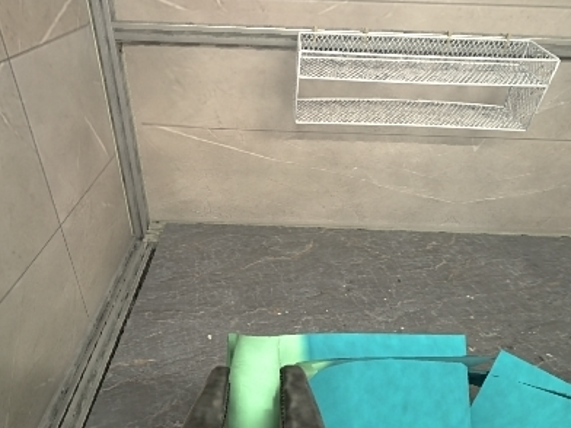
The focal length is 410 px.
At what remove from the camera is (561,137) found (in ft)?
2.919

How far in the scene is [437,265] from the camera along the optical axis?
86.5 centimetres

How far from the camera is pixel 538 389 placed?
0.171m

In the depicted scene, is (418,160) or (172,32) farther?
(418,160)

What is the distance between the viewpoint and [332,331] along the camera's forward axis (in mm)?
702

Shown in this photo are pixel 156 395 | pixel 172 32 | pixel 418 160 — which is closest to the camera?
pixel 156 395

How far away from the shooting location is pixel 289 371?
92mm

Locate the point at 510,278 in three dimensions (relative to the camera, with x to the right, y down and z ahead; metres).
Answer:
(0.450, 0.132, 0.845)

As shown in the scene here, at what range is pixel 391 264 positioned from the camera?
85.9 cm

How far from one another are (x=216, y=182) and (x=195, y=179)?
0.153 feet

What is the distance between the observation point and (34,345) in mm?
562

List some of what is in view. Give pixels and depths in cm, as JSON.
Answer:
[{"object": "white wire mesh basket", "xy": [542, 83], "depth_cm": 70.6}]

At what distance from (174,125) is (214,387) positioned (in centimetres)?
82.3

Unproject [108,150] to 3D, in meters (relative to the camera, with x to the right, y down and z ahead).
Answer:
(-0.360, -0.126, 0.800)

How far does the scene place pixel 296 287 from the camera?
0.784 m

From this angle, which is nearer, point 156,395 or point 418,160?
point 156,395

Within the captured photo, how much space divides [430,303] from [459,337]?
65.0 centimetres
